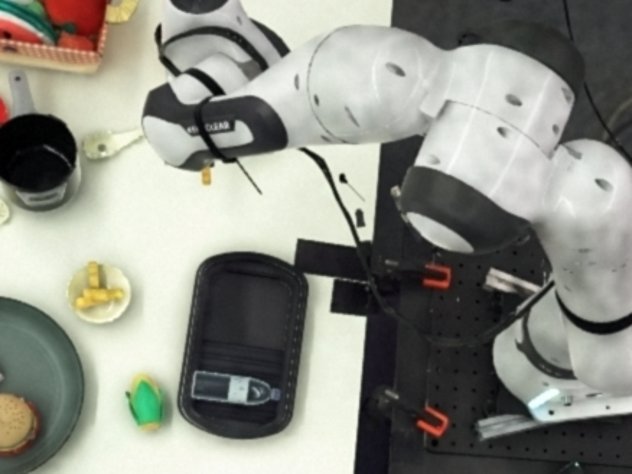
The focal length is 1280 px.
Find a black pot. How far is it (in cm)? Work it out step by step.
Location: (42, 146)
Endpoints: (13, 101), (56, 209)
Size in the image = √((56 − 13)² + (209 − 101)²) = 116 px
Actual size ≈ 15.2 cm
Depth = focal length × actual size ÷ size in the image = 1280 × 15.2 ÷ 116 = 167.7 cm
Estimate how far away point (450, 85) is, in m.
1.134
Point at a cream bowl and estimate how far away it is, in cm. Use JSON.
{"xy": [114, 282], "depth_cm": 173.7}
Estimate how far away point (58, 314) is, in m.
1.728
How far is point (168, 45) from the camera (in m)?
1.420
